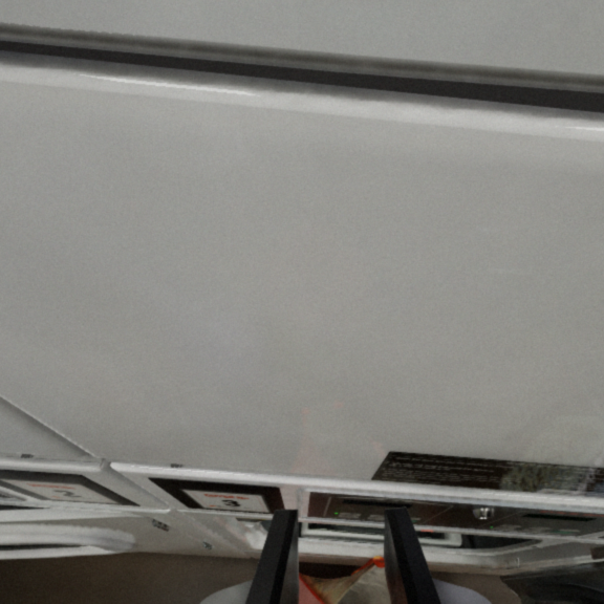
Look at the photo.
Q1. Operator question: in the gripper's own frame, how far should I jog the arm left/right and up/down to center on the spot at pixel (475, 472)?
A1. Right: 94 mm, down: 40 mm.

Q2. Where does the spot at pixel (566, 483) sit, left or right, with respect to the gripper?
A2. Right.

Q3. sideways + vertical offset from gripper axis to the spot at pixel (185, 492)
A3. Left: 155 mm, down: 108 mm.

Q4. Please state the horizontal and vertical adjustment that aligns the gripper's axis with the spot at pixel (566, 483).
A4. Right: 164 mm, down: 53 mm.

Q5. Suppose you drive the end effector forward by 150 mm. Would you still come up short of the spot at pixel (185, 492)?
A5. Yes.

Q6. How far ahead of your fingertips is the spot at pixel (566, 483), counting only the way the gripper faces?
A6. 133 mm.

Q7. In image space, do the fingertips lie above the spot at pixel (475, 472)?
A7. No.

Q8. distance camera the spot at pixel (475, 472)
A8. 222 mm.

